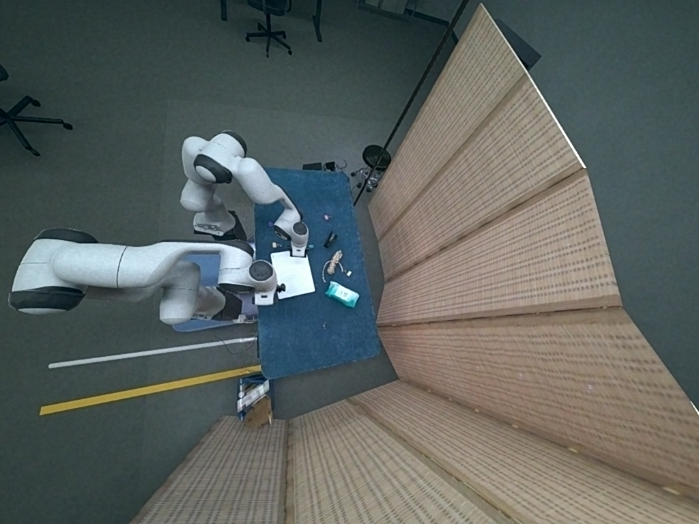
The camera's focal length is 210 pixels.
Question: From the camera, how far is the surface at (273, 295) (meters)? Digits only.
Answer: 0.775

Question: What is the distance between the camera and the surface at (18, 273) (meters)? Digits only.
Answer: 0.466

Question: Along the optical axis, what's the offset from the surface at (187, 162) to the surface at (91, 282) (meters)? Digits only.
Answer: -0.289

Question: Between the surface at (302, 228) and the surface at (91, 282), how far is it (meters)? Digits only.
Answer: 0.682

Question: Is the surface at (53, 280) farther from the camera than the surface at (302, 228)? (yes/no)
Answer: no

